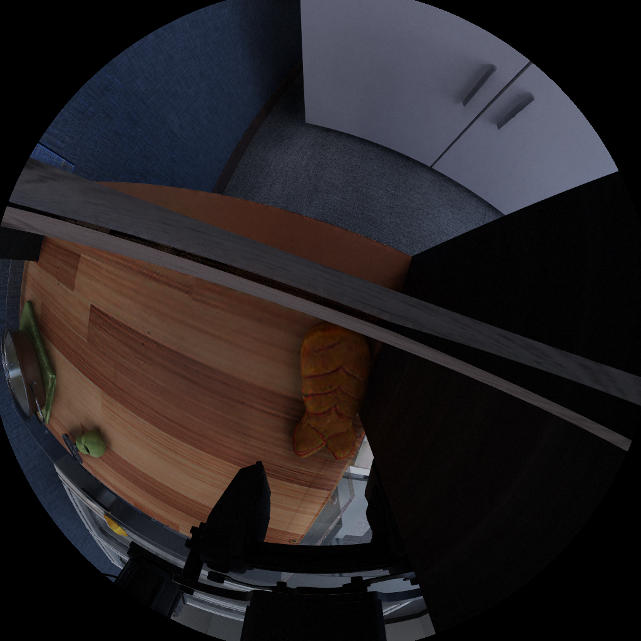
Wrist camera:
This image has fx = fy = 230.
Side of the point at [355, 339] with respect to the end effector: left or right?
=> Going by the photo, right.
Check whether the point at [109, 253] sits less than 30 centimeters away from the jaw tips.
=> yes
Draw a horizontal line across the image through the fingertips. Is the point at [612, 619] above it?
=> No.
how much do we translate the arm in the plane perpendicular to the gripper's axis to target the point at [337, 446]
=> Approximately 1.0 centimeters to the right and 1.3 centimeters up.
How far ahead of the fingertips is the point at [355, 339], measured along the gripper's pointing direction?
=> 1.7 centimeters along the approach axis.
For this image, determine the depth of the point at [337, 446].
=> It's roughly 10.2 centimeters from the lens.
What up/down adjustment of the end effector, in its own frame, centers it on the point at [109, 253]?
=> The up/down move of the end effector in its own frame that lines it up with the point at [109, 253] is 11.5 centimeters up.
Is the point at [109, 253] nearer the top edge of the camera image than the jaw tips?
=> Yes.
